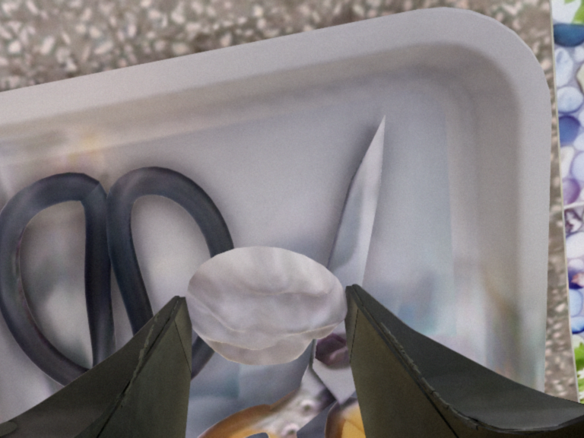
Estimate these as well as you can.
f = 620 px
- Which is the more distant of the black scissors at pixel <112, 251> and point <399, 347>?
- The black scissors at pixel <112, 251>
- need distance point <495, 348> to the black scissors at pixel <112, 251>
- 0.139 m
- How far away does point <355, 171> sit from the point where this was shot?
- 0.197 m
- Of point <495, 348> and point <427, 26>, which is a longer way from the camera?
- Point <495, 348>
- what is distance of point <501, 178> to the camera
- 0.193 m
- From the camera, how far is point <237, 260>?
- 0.134 m
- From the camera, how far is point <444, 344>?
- 0.233 m
